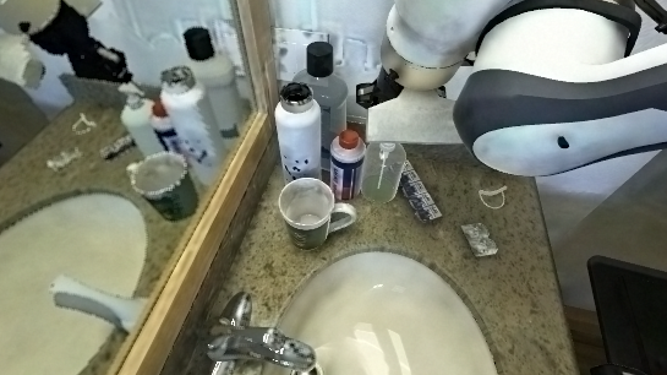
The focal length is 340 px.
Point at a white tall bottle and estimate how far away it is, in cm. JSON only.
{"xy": [305, 110], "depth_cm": 49.7}
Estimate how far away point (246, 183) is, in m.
0.586
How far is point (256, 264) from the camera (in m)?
0.584
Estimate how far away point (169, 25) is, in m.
0.344
